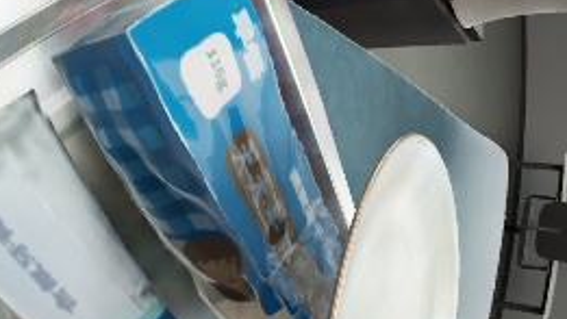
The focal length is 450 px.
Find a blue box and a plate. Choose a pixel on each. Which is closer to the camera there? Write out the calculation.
Blue box: at (198, 166), depth ≈ 11.6 cm
Plate: at (392, 246), depth ≈ 15.1 cm
Depths: 11.6 < 15.1
Closer to the camera: blue box
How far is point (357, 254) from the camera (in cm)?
12.5
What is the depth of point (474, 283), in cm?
63.3
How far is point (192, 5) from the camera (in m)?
0.115
